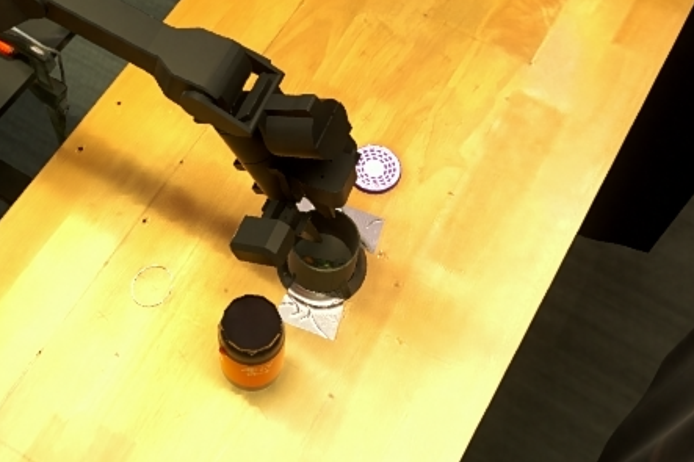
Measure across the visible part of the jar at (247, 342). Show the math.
Real size ≈ 6.8 cm
Edges: (218, 342), (284, 342)
Apparent size = 284 − 218 = 66 px
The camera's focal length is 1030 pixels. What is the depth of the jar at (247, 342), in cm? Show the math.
Distance = focal length × real size ÷ apparent size = 1030 × 6.8 ÷ 66 = 106.1 cm
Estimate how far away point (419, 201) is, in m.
1.25
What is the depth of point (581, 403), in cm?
197.9
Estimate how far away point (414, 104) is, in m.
1.32
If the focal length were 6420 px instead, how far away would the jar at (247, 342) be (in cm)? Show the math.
Distance = focal length × real size ÷ apparent size = 6420 × 6.8 ÷ 66 = 661.5 cm
